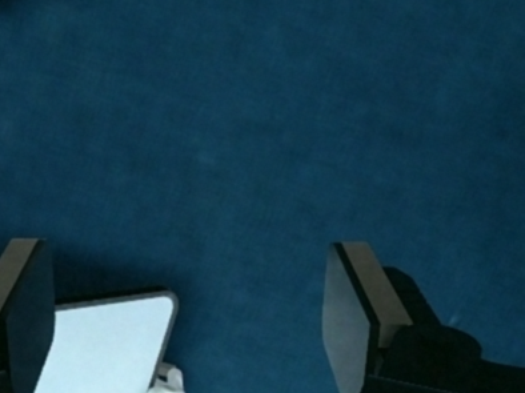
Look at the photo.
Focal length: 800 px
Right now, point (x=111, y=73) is 25.3 centimetres from the gripper tips.
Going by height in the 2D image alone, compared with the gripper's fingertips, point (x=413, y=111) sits higher.
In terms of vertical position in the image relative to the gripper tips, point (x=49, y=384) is further down.
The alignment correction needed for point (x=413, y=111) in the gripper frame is 10.8 centimetres to the right and 1.9 centimetres down.
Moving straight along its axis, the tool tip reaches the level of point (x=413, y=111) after 24.9 centimetres.
